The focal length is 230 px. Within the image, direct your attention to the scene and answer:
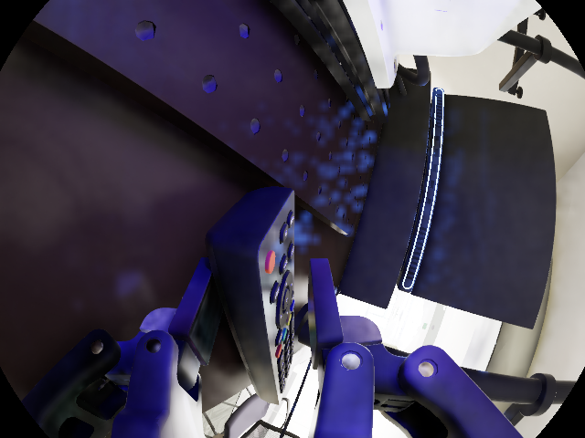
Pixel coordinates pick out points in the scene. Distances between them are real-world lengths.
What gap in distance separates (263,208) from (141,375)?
0.07m

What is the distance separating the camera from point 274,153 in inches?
3.61

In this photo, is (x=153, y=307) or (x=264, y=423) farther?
(x=264, y=423)

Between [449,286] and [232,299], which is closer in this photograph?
[232,299]

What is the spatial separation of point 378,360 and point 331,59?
133 mm

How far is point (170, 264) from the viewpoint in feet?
0.24

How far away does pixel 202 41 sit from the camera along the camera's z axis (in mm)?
46

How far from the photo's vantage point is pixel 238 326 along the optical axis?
0.267 ft

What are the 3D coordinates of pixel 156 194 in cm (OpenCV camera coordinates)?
(-4.3, -0.8, 6.3)

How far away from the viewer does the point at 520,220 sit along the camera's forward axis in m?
0.23

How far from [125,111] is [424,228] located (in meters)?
0.37

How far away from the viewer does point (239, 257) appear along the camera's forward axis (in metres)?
0.06

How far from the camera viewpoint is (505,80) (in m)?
0.30

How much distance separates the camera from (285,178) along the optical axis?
0.343ft

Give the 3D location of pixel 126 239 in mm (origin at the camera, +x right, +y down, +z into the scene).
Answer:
(-51, 6, 56)

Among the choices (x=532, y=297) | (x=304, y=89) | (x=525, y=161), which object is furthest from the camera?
(x=525, y=161)

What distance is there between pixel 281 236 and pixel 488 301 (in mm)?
364
